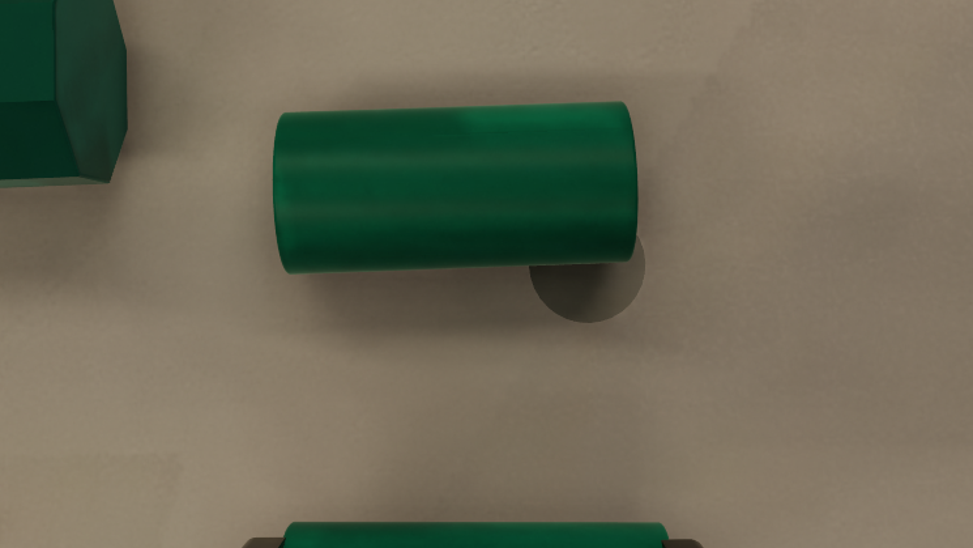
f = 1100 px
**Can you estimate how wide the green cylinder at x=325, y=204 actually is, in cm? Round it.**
Maybe 3cm.

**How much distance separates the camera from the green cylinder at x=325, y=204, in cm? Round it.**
That's 18cm.

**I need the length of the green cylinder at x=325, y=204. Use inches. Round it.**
Estimated 2in.

